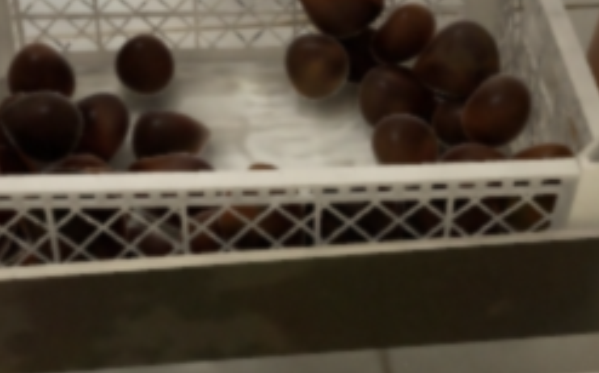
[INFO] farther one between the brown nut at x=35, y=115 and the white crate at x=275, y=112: white crate
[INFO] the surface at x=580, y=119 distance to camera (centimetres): 68.4
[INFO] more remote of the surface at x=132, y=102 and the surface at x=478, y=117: surface at x=132, y=102
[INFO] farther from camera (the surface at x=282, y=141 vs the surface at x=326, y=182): surface at x=282, y=141
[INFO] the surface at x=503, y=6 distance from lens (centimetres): 88.1
